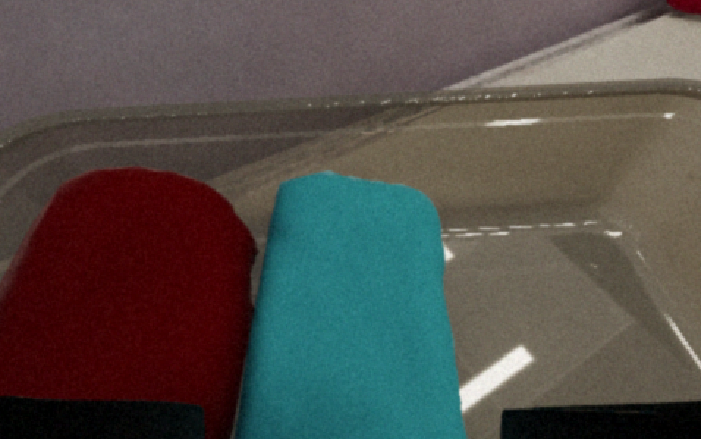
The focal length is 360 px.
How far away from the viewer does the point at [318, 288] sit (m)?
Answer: 0.18 m.
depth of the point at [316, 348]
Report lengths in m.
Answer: 0.16 m.
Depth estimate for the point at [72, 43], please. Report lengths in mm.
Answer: 223 mm.
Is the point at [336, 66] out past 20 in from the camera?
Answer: No.
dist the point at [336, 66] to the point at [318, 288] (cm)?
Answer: 24 cm.
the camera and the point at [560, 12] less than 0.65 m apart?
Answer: Yes.
